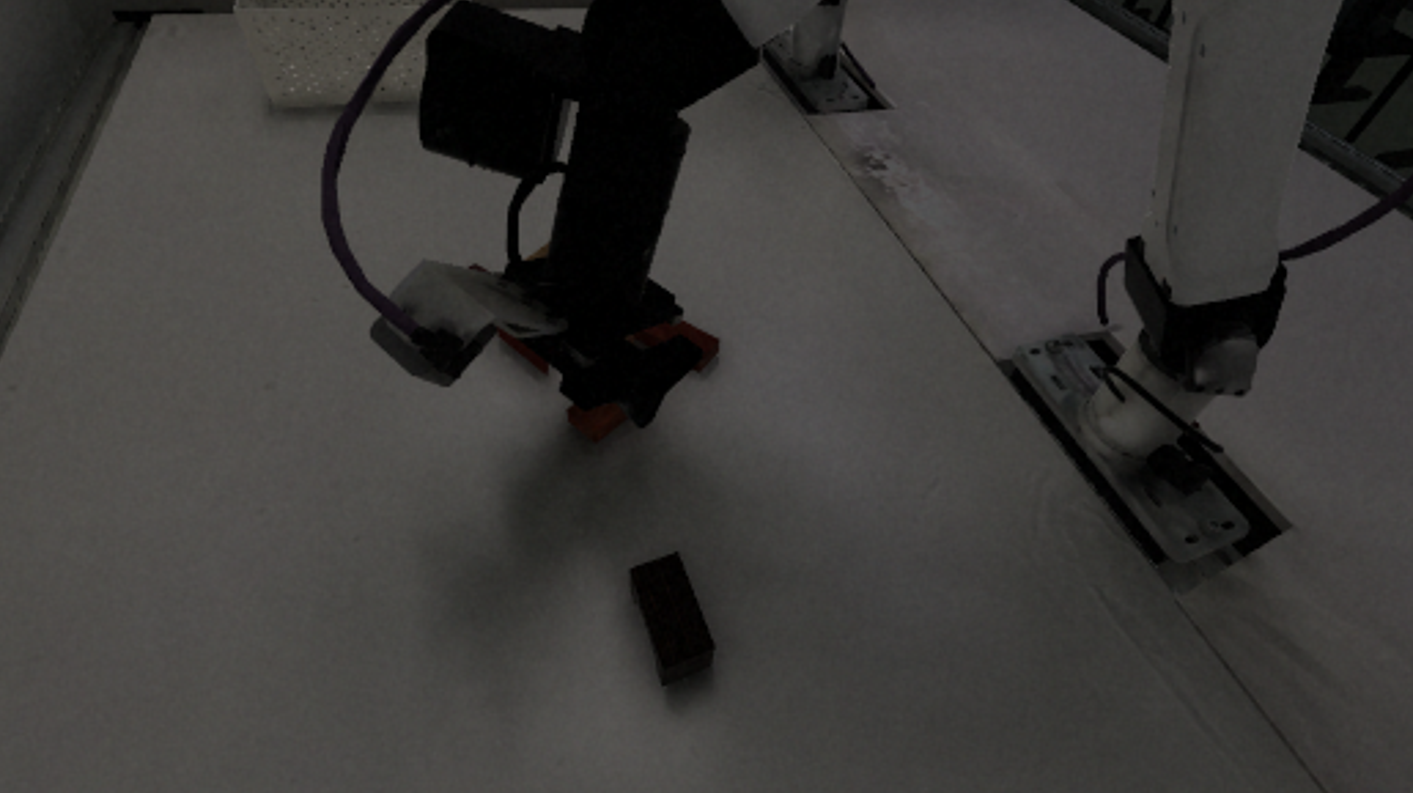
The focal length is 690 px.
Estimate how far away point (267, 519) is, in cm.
41.1
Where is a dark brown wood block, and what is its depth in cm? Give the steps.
Position in the image: (676, 654)
Endpoints: (653, 559), (691, 674)
Size in the image = √((691 - 653)² + (674 - 559)²) = 121 px
Actual size ≈ 6.4 cm
Distance from the camera = focal length · actual size / size in the image = 690 · 6.4 / 121 = 36.5 cm
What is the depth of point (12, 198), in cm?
60.2
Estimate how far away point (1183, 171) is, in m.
0.346
